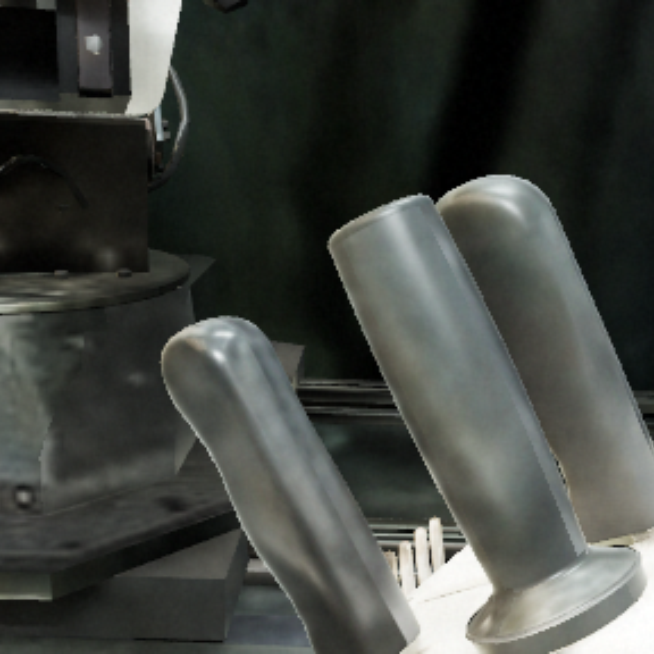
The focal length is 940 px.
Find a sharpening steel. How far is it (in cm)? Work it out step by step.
Pixel: (423, 284)
Edge pixels: (412, 195), (571, 644)
Span in the image = √((571 - 412)² + (644 - 195)²) = 476 px
Actual span ≈ 5.5 cm
Distance = focal length × actual span / span in the image = 940 × 5.5 / 476 = 10.9 cm
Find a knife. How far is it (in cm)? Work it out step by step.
Pixel: (264, 428)
Edge pixels: (239, 519), (335, 467)
Span in the image = √((335 - 239)² + (519 - 467)²) = 109 px
Actual span ≈ 1.5 cm
Distance = focal length × actual span / span in the image = 940 × 1.5 / 109 = 12.9 cm
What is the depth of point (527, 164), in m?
0.50
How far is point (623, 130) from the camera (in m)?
0.50
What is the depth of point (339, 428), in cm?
51.7
